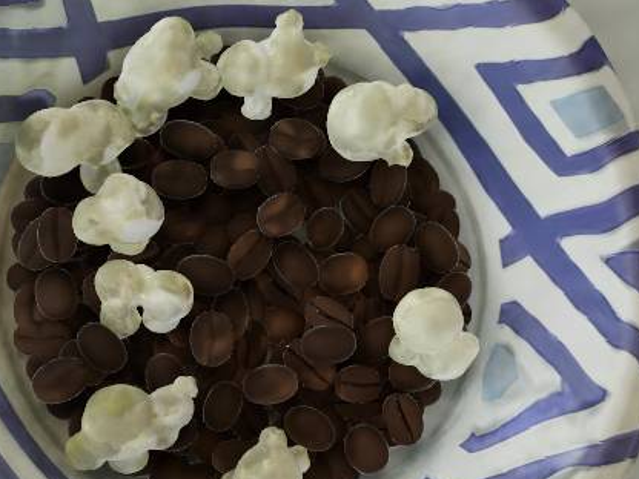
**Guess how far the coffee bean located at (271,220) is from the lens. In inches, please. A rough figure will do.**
9 inches.

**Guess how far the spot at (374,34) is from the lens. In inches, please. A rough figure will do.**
9 inches.

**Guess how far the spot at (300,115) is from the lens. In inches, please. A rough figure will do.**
9 inches.

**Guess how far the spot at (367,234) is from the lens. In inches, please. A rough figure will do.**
9 inches.

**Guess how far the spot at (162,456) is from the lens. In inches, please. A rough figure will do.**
8 inches.

